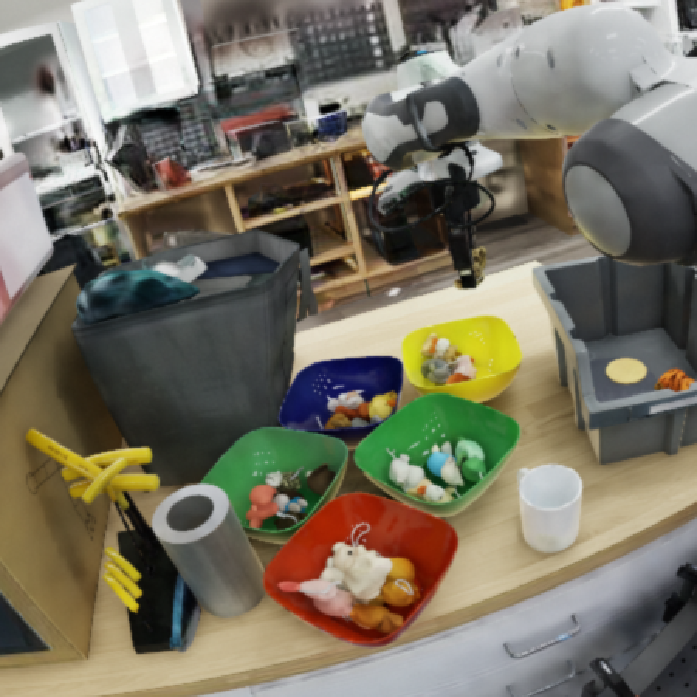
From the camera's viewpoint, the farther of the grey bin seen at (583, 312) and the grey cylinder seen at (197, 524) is the grey bin.
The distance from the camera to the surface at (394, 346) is 48 inches.
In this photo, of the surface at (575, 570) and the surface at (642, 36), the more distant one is the surface at (575, 570).
